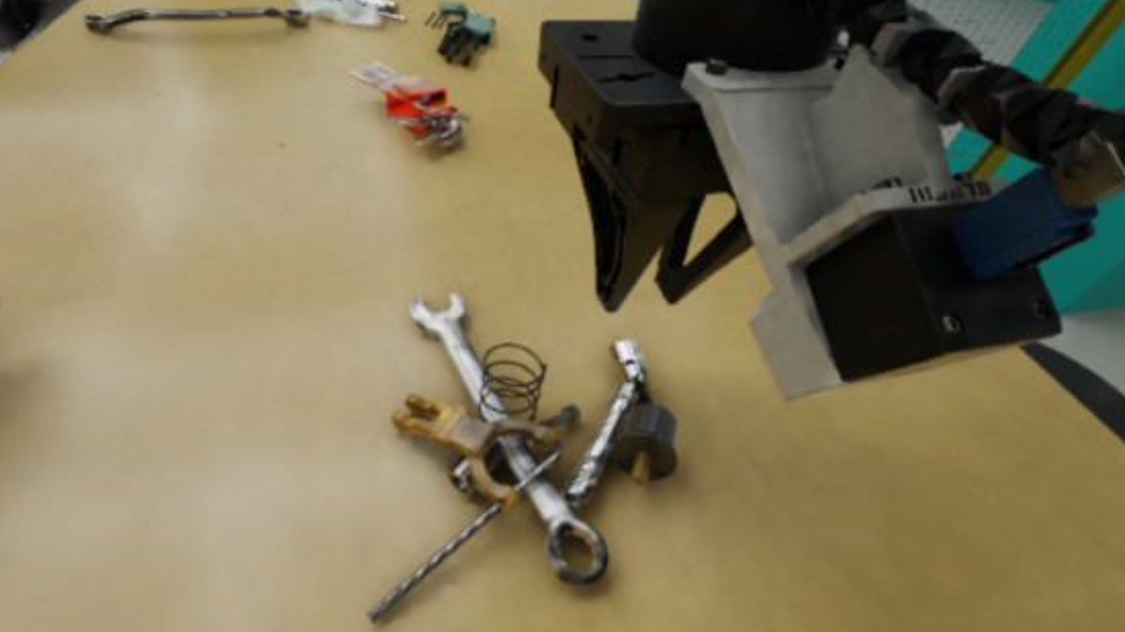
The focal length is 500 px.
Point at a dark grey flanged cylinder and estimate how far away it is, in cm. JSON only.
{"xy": [651, 463], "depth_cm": 21.7}
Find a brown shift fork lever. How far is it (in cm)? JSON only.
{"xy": [475, 438], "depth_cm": 20.3}
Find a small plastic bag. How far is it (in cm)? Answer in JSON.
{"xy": [346, 17], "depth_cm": 57.9}
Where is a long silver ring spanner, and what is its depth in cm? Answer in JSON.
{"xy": [107, 25], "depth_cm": 50.1}
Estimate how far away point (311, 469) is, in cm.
21.5
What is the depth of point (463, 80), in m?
0.502
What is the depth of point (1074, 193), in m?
0.079
